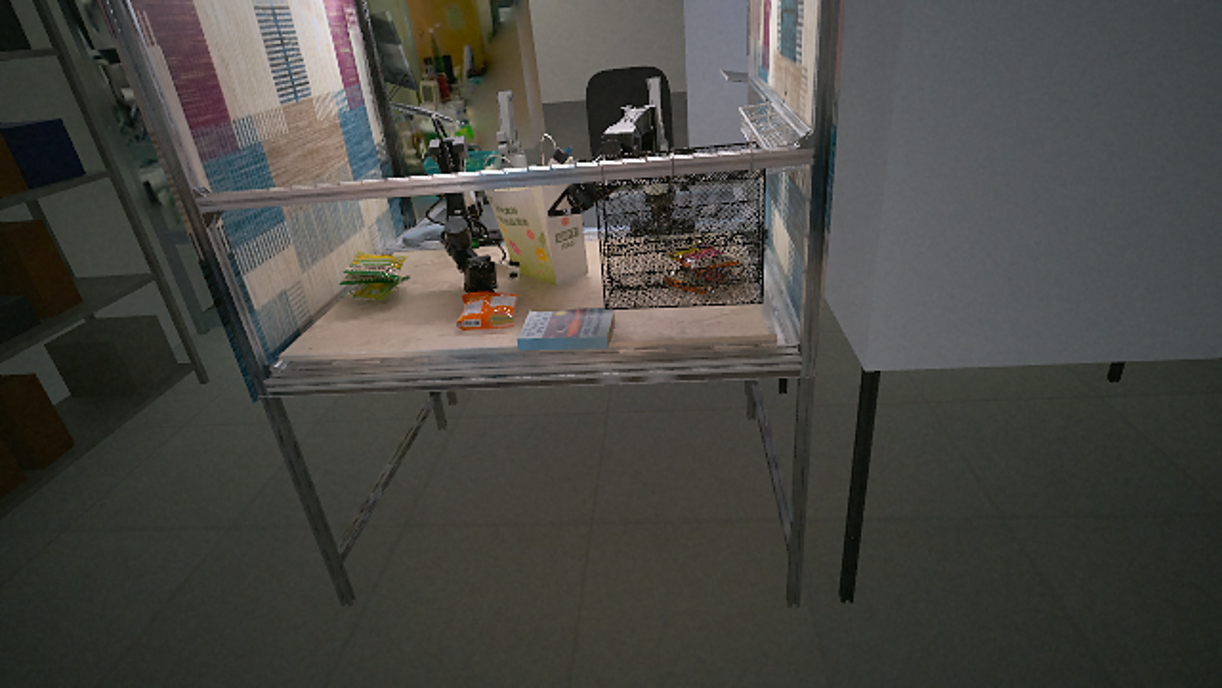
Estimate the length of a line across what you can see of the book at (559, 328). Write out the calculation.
True span ≈ 20.1 cm
Edges: (523, 328), (614, 328)
Apparent span = 614 - 523 = 91 px
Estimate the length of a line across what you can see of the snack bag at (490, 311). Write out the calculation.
True span ≈ 12.2 cm
Edges: (464, 311), (513, 311)
Apparent span = 513 - 464 = 49 px
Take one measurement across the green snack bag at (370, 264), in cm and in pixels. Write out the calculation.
True span ≈ 12.4 cm
Edges: (351, 263), (400, 267)
Apparent span = sqrt((400 - 351)^2 + (267 - 263)^2) = 49 px
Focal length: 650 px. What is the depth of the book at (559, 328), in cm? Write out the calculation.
Distance from the camera = focal length * true span / apparent span = 650 * 20.1 / 91 = 143.6 cm
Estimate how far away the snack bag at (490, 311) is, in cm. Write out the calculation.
Distance from the camera = focal length * true span / apparent span = 650 * 12.2 / 49 = 161.8 cm
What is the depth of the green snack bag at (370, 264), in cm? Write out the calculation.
Distance from the camera = focal length * true span / apparent span = 650 * 12.4 / 49 = 164.5 cm
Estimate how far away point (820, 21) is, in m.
1.040
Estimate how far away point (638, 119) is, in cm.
156.7
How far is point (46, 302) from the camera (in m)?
2.390
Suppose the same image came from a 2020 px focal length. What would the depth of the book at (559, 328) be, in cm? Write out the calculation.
Distance from the camera = focal length * true span / apparent span = 2020 * 20.1 / 91 = 446.2 cm
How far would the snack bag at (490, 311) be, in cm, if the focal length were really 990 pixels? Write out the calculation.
Distance from the camera = focal length * true span / apparent span = 990 * 12.2 / 49 = 246.5 cm
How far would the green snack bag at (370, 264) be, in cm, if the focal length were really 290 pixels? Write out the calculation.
Distance from the camera = focal length * true span / apparent span = 290 * 12.4 / 49 = 73.4 cm
